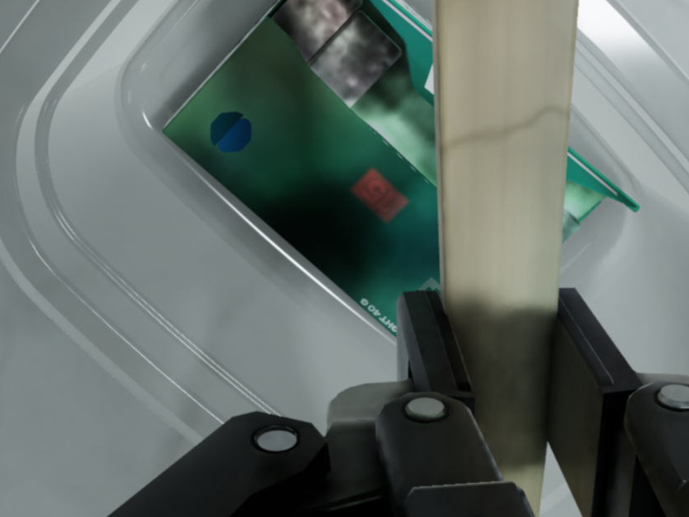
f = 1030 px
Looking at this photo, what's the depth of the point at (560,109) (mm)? 144 millimetres.
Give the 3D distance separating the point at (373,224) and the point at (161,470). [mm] 97 millimetres.
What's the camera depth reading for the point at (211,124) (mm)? 238 millimetres.
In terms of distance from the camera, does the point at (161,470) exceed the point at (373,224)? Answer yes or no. Yes.
